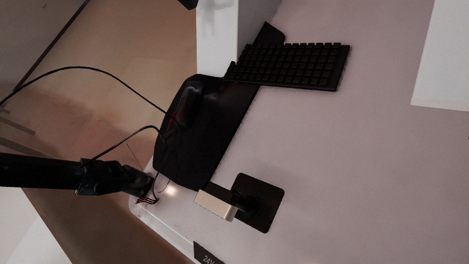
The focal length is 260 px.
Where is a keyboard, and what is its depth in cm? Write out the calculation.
Pixel: (259, 71)
Opposite edges: (238, 58), (343, 67)
Apparent size = √((343 - 238)² + (67 - 58)²) = 105 px
Physical size ≈ 25.7 cm
Distance from the camera = focal length · physical size / apparent size = 260 · 25.7 / 105 = 63.6 cm
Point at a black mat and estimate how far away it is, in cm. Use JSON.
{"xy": [225, 107], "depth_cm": 63.9}
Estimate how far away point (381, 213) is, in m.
0.386
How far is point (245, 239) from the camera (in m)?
0.467
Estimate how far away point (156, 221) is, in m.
0.593
